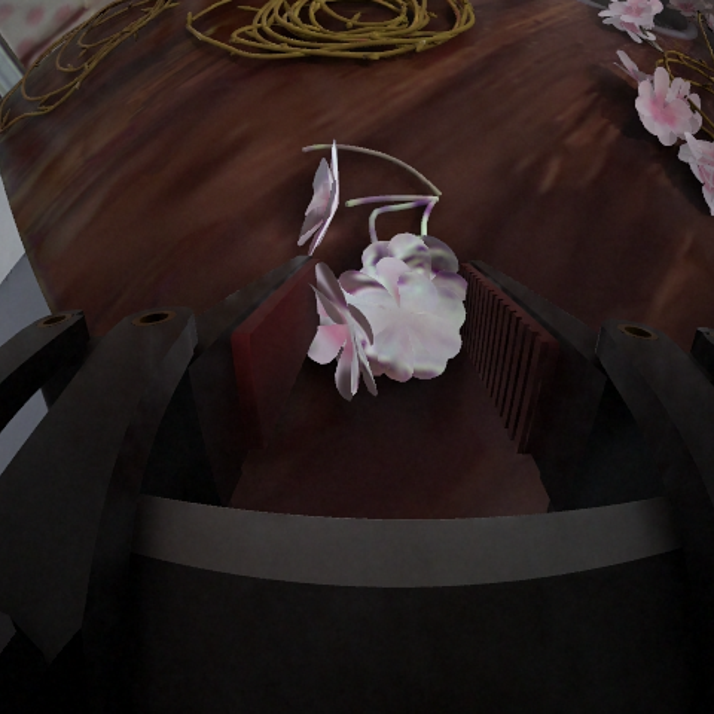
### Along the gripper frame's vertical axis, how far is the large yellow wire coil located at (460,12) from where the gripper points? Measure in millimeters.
Go 165 millimeters up.

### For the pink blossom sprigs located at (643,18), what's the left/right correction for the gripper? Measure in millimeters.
From here, 199 millimeters right.

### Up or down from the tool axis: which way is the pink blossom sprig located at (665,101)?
Move up.

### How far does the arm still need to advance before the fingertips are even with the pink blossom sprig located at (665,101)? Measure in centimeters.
About 7.3 centimeters along the axis.

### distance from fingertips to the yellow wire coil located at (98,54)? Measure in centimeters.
I'd put it at 31.0 centimeters.

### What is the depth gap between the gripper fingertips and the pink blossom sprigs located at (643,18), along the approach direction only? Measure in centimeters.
Still 13.9 centimeters.

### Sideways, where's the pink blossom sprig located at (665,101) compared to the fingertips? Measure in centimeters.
16.0 centimeters right or so.

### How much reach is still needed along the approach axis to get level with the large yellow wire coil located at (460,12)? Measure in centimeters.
13.6 centimeters or so.

